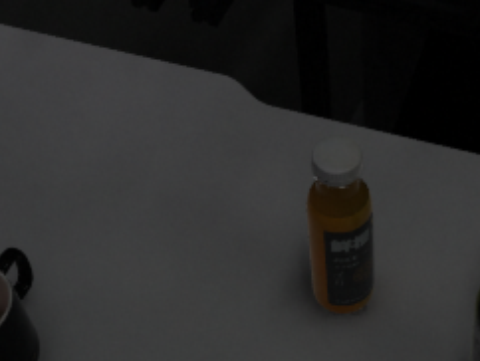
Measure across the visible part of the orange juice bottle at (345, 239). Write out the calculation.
True span ≈ 5.0 cm
Endpoints: (309, 242), (372, 237)
Span in pixels = √((372 − 309)² + (242 − 237)²) = 63 px
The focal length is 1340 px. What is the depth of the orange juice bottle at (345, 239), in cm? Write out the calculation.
Depth = focal length × true span ÷ span in pixels = 1340 × 5.0 ÷ 63 = 106.3 cm
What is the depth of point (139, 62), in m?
1.374
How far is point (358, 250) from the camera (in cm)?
107.9
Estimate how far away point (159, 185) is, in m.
1.270
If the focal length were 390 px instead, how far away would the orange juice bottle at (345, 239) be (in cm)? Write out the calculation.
Depth = focal length × true span ÷ span in pixels = 390 × 5.0 ÷ 63 = 31.0 cm
